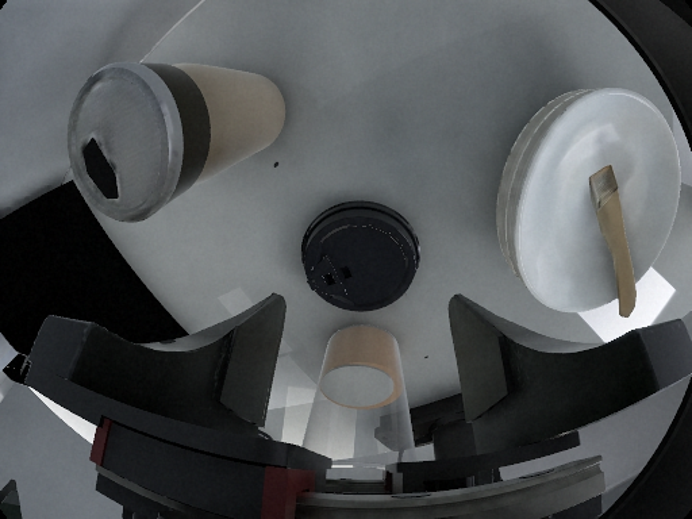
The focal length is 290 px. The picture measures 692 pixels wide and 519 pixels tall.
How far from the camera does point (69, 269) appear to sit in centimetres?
18.0

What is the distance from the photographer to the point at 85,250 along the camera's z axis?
0.661 ft

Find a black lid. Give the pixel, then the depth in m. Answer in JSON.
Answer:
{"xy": [354, 261], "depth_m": 0.209}

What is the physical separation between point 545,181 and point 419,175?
8.4cm

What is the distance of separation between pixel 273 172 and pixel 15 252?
0.775 feet

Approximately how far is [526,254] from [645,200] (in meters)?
0.12

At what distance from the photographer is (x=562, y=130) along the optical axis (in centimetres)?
11.8

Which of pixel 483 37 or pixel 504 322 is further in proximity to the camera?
pixel 483 37

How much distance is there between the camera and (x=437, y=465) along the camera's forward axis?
0.06m

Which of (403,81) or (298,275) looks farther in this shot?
(298,275)

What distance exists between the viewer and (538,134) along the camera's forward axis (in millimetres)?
123

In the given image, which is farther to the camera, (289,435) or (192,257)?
(289,435)

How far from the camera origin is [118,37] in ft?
0.34

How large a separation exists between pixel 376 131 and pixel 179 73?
0.13 meters

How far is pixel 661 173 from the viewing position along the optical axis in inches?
4.51

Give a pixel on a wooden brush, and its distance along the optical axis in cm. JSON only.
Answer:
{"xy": [627, 288], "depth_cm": 14.7}

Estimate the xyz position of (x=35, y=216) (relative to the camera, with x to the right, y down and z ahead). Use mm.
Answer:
(-276, -38, 154)

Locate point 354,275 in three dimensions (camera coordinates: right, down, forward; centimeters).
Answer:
(0.6, 1.1, 21.5)

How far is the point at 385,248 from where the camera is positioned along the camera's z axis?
20.2 centimetres
